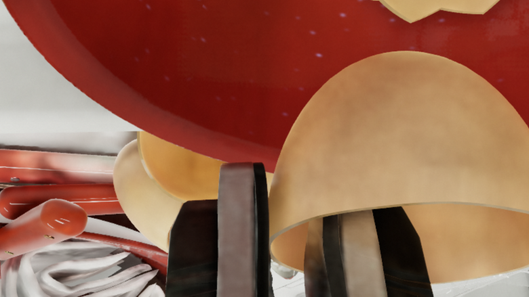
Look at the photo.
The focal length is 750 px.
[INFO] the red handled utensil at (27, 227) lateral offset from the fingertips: left by 8 cm
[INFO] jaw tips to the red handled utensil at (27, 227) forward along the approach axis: 9 cm
